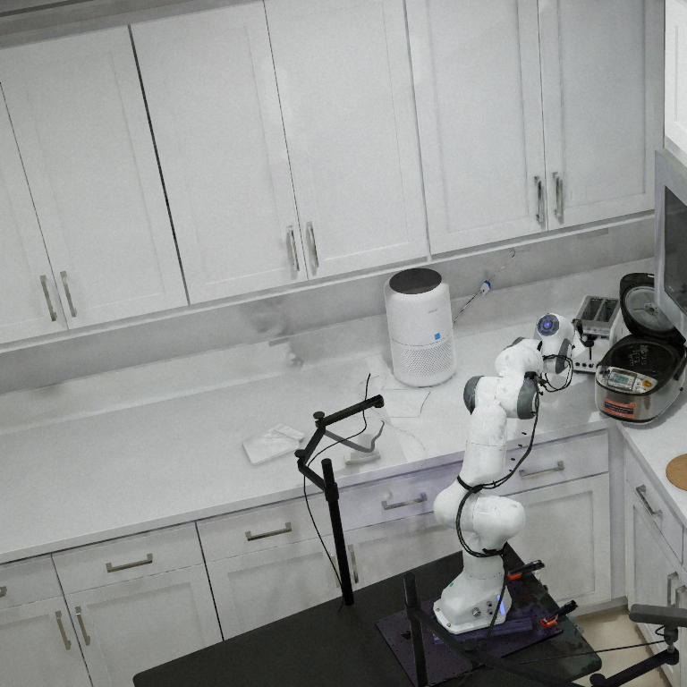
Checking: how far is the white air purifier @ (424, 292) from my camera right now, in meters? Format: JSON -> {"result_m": 4.3}
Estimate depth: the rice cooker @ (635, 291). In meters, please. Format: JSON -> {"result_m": 4.1}
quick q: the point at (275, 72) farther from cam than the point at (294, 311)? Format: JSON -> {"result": false}
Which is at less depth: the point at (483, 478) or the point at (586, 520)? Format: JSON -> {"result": "point at (483, 478)"}
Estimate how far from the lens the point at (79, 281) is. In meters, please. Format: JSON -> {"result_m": 3.9}
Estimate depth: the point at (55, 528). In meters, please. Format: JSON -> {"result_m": 4.0}
